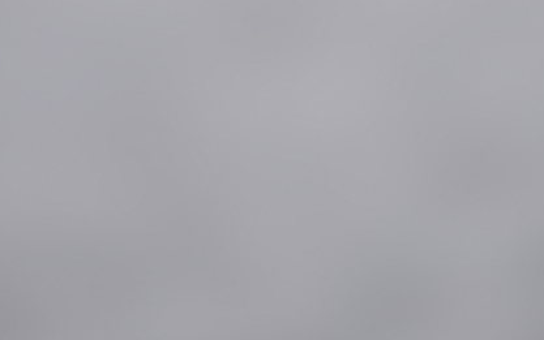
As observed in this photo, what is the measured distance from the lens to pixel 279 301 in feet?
3.611

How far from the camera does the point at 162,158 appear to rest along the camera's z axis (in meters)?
0.991

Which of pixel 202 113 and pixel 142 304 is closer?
pixel 202 113

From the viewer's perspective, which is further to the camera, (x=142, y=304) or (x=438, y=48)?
(x=142, y=304)

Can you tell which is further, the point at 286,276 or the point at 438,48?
the point at 286,276

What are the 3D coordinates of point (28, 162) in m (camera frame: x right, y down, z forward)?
(-0.249, -0.009, 0.987)

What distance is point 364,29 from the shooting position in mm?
921

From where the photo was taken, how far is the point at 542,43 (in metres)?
0.936

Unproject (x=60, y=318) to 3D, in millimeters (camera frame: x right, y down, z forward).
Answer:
(-238, 168, 1099)

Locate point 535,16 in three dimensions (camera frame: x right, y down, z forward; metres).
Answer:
(0.264, -0.154, 0.920)

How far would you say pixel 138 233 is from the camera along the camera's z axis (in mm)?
1041

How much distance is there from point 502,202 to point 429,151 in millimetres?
113

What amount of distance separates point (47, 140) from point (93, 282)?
0.611ft

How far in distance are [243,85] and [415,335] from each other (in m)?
0.399

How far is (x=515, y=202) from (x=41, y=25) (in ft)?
1.768

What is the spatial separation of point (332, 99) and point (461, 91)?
135mm

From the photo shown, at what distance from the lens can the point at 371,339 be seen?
1139 mm

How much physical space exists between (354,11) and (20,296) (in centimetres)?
49.4

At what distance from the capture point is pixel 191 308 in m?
1.100

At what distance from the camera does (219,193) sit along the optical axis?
40.05 inches

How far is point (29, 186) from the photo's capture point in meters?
1.003
